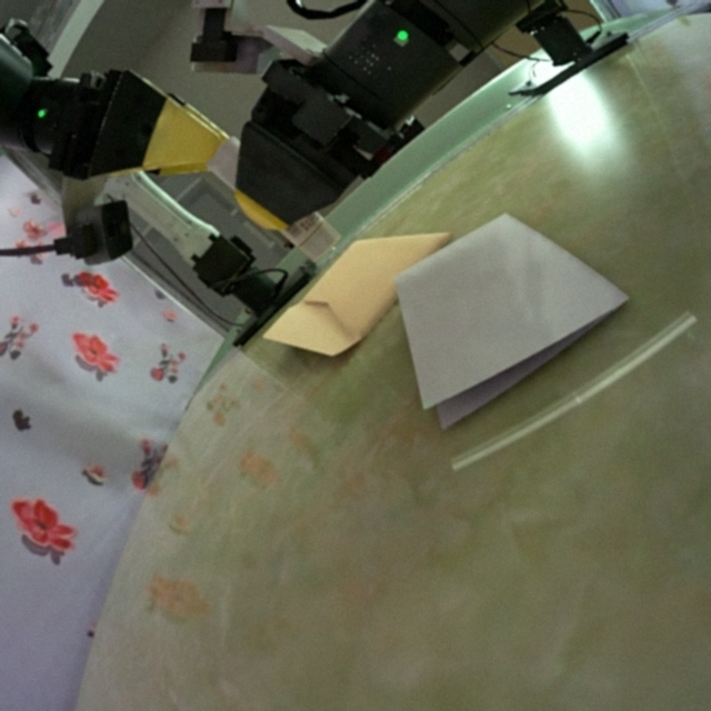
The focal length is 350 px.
Please tell me the depth of point (x=464, y=458) as seen from the camera. Tell me briefly.

Around 113 millimeters.

Point (x=162, y=440) — depth? Tell me briefly.

Approximately 604 millimeters.

What's the distance from my viewpoint to the folded paper located at (x=518, y=284)? Tell me briefly.

Roughly 138 millimeters from the viewpoint.

